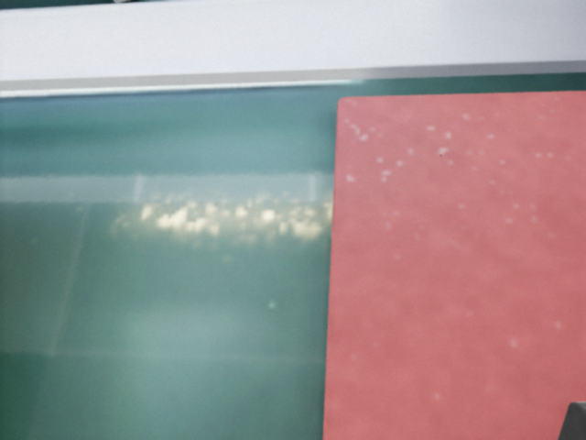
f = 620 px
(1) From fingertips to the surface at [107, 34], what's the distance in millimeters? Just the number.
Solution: 186
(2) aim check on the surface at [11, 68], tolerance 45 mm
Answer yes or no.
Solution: No
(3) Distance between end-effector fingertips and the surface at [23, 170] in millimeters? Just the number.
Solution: 161
